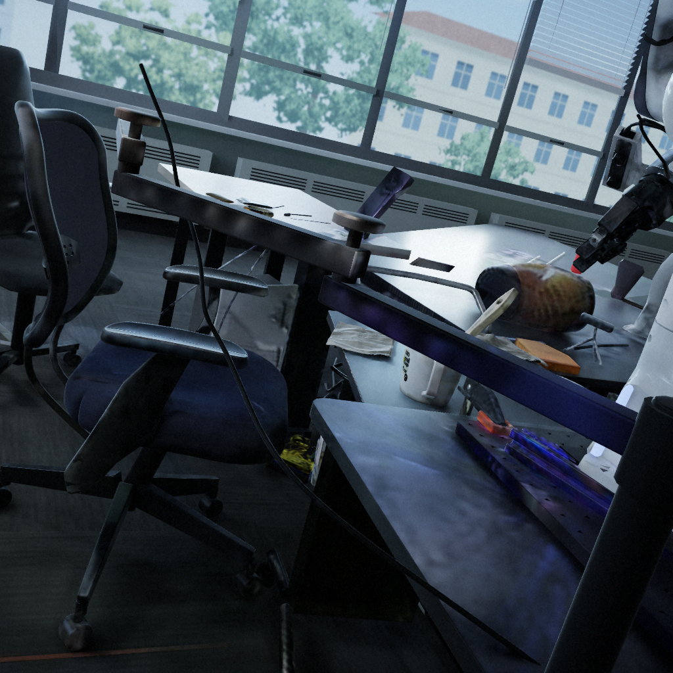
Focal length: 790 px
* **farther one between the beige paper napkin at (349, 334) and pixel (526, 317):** Pixel (526, 317)
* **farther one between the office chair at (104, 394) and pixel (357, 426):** The office chair at (104, 394)
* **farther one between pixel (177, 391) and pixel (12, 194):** Pixel (12, 194)
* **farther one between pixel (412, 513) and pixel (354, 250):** Pixel (412, 513)
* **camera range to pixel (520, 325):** 2.61 m
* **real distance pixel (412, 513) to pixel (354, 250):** 0.23 m
